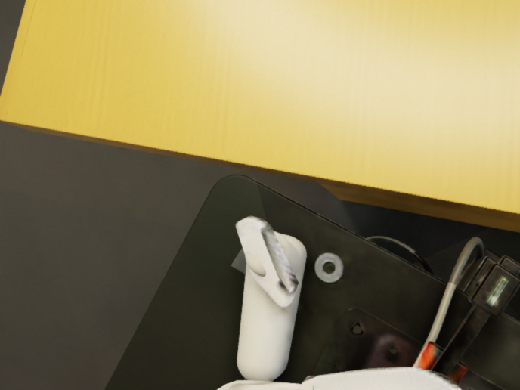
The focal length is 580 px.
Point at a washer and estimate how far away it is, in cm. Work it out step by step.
Location: (332, 277)
Opposite edges: (329, 252), (329, 282)
Size in the image = 282 − 252 = 30 px
Physical size ≈ 2.0 cm
Depth = focal length × physical size ÷ size in the image = 580 × 2.0 ÷ 30 = 38.7 cm
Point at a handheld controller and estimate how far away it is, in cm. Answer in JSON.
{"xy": [267, 334], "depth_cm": 36.1}
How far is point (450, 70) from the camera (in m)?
0.395
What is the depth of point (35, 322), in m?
1.511
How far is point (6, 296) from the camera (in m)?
1.539
